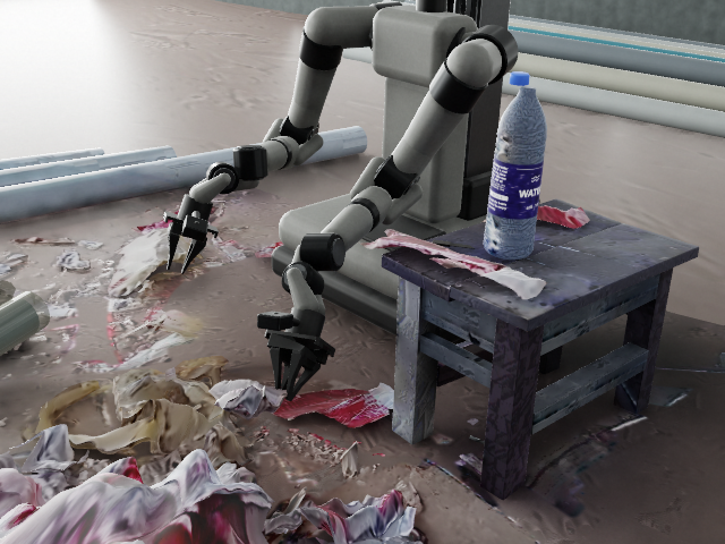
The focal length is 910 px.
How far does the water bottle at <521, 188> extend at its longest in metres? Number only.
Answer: 0.26
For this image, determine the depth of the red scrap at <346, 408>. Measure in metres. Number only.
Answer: 1.58
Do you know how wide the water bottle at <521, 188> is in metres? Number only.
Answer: 0.07
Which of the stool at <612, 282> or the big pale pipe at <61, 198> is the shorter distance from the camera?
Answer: stool
